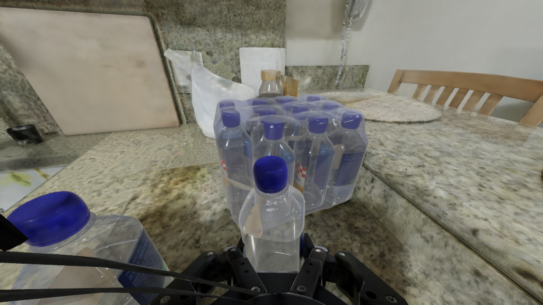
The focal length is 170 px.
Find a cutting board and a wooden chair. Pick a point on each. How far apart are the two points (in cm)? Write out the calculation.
Cutting board: pixel (84, 88), depth ≈ 55.7 cm
Wooden chair: pixel (449, 78), depth ≈ 64.5 cm
Offset in the image plane ≈ 132.1 cm
Depth offset = 64.5 - 55.7 = 8.8 cm
Straight-line distance = sqrt(offset in the image plane^2 + depth offset^2) = sqrt(132.1^2 + 8.8^2) = 132.4 cm
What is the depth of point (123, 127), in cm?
64.5
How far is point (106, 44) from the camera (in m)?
0.519
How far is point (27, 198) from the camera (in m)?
0.348
